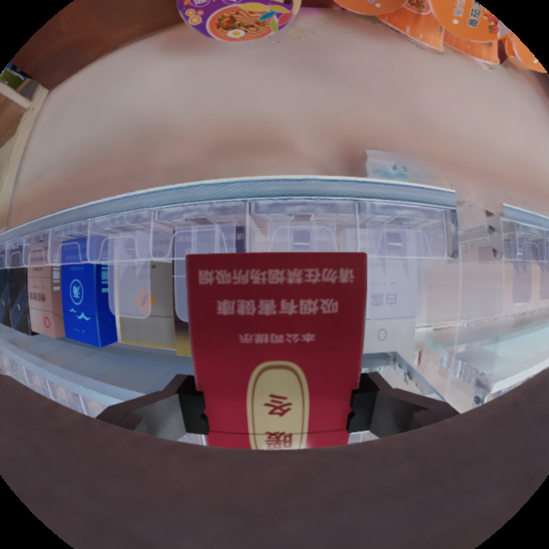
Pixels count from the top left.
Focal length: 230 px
Q: The black box at (15, 278) vs the surface at (305, 263): how much deeper into the scene is the first? (in inches) Number only.
A: 3.1
Q: Distance of the pinkish cigarette pack at (39, 291) from camera < 2.8in? Reply YES or NO.
A: NO.
Q: How far does the surface at (82, 423) lie from the point of view of this shot? (in inches) Number only.
A: 1.2
Q: How far away does the surface at (447, 471) sit from the point where this was shot? (in inches) Number only.
A: 0.8
Q: how far away is the surface at (171, 310) from the camera in this shot
(in inches) Number only.
A: 6.4
